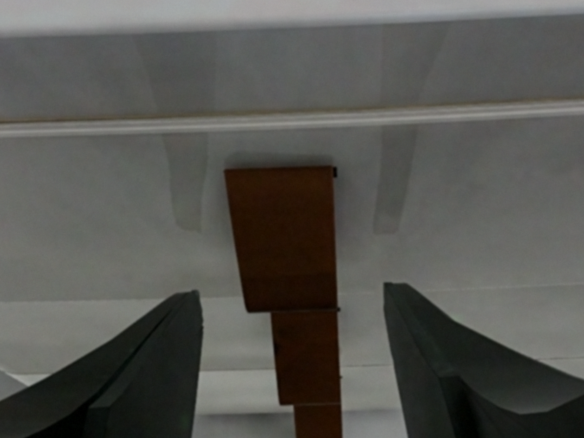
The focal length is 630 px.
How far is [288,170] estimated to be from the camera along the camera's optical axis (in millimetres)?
117

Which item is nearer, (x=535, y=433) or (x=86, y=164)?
(x=535, y=433)

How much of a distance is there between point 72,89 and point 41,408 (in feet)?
0.161

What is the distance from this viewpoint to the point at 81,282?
0.167 meters

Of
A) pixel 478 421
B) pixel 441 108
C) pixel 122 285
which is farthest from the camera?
pixel 122 285

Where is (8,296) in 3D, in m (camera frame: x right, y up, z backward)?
(-0.077, -0.021, -0.176)

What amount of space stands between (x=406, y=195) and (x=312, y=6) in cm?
4.9

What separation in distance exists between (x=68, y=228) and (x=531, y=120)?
0.098 m

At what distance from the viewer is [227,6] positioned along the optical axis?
0.091 meters

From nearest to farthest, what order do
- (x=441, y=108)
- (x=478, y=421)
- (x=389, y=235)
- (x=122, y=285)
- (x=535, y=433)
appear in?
1. (x=535, y=433)
2. (x=478, y=421)
3. (x=441, y=108)
4. (x=389, y=235)
5. (x=122, y=285)

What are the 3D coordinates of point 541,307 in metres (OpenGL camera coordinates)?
(0.077, -0.027, -0.189)

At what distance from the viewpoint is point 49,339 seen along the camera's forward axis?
215 millimetres

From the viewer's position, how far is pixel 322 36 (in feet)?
0.303

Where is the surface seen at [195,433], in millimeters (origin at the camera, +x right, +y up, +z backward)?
(-48, -107, -313)

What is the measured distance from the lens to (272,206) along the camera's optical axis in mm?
121

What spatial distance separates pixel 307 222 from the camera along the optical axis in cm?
12.2

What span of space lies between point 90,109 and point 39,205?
0.034m

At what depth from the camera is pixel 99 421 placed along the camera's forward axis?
3.16 inches

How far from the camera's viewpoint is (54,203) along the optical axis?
13.1cm

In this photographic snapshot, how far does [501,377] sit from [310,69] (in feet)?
0.174

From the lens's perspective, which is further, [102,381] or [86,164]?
[86,164]

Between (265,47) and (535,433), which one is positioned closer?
(535,433)
